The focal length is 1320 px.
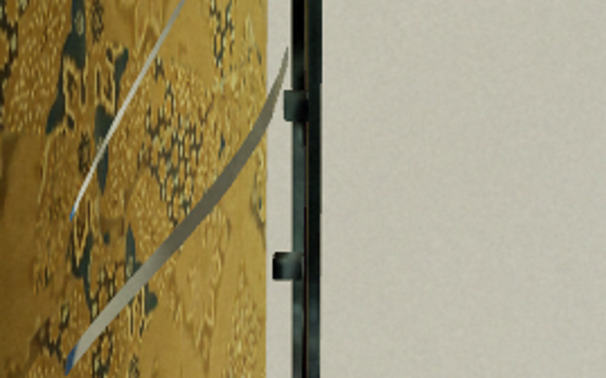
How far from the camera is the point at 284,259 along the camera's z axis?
0.607 ft

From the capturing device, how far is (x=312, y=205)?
0.177 meters

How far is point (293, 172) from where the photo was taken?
19.5cm

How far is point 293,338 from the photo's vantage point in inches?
7.97

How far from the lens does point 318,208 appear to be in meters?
0.177

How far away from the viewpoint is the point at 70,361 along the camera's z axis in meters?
0.378

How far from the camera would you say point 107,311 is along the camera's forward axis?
35.0 centimetres

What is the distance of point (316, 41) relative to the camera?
17.0cm

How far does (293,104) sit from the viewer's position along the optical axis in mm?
178
